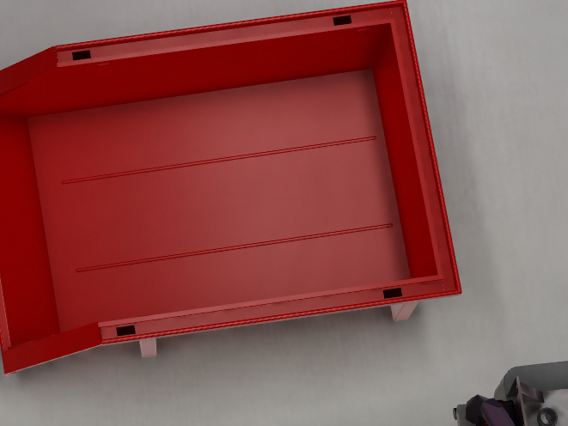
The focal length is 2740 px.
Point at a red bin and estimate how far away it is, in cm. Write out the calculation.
Location: (196, 149)
Edge pixels: (188, 27), (231, 327)
Size in the image = √((231 − 188)² + (327 − 27)²) = 303 px
Actual size ≈ 12.2 cm
Distance = focal length × actual size ÷ size in the image = 2740 × 12.2 ÷ 303 = 110.3 cm
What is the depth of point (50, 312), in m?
1.136
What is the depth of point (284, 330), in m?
1.141
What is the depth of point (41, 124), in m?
1.156
